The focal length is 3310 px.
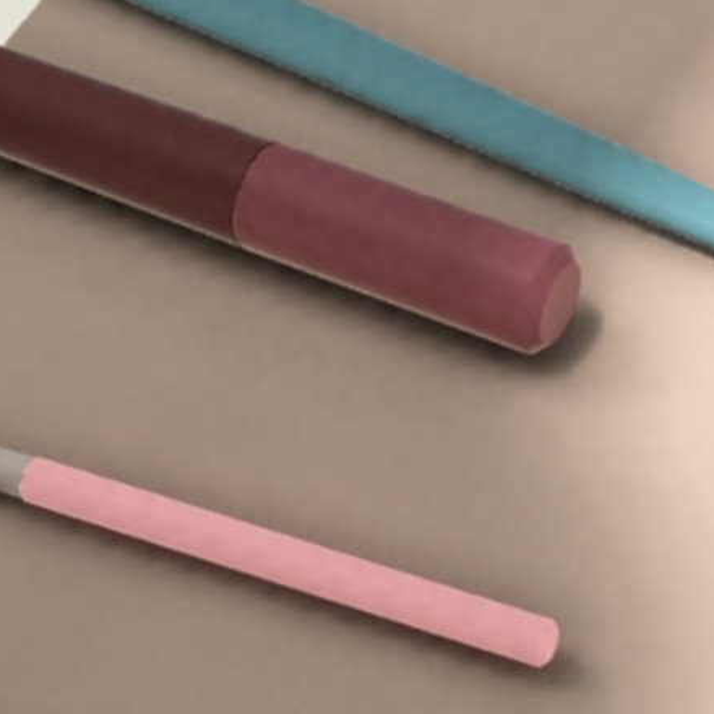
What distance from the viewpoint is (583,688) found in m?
0.365

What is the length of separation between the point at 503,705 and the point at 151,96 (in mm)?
112

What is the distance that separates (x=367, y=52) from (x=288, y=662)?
0.098m

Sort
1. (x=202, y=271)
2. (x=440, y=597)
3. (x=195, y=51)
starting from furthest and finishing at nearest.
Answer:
1. (x=195, y=51)
2. (x=202, y=271)
3. (x=440, y=597)

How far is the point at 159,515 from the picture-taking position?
0.379 m

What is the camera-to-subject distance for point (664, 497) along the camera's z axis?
384mm

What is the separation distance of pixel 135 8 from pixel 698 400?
4.13 inches

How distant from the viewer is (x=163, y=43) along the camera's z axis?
0.446 meters

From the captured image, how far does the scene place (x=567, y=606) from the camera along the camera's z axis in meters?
0.373

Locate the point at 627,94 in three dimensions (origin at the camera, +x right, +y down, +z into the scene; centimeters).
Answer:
(3.5, -3.4, 43.3)

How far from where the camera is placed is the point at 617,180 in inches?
16.31

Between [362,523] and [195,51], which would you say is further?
[195,51]

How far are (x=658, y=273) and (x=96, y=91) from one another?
0.074 meters

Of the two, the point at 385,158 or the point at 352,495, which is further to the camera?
the point at 385,158

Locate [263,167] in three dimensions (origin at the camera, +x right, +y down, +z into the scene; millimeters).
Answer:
(-11, -23, 406)

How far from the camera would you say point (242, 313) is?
409mm

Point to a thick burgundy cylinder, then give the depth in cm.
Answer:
(294, 218), 40.3 cm

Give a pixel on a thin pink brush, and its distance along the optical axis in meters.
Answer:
(435, 612), 0.367 meters

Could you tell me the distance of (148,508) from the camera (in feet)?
1.245
